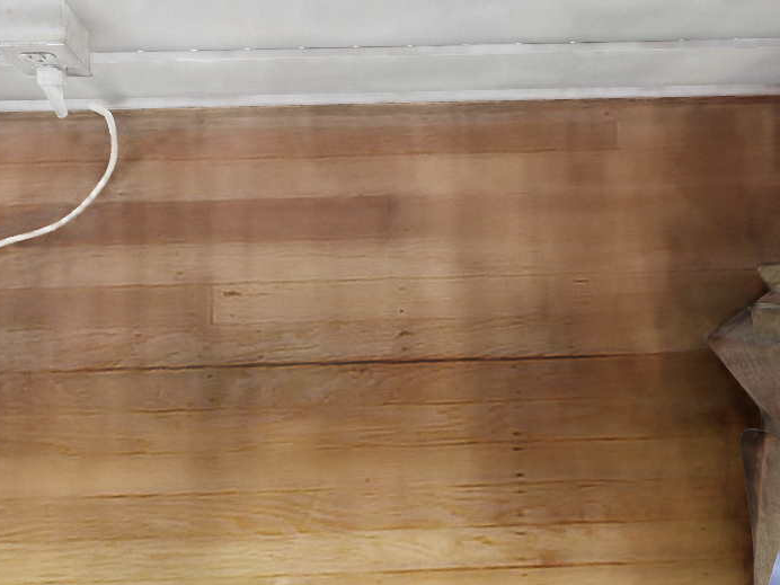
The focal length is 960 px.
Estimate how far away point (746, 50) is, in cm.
107.2
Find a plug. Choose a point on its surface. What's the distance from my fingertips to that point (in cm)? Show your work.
Where the fingertips would meet: at (315, 424), depth ≈ 9.8 cm
Plug: at (51, 81), depth ≈ 93.9 cm
Forward = object depth - fingertip depth = 93.9 - 9.8 = 84.1 cm
Right of the fingertips ≈ -28.5 cm
Down from the fingertips ≈ -24.7 cm
Distance = sqrt(forward^2 + right^2 + down^2) = sqrt(84.1^2 + (-28.5)^2 + (-24.7)^2) = 92.2 cm
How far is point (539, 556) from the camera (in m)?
1.217
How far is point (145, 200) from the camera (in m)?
1.212
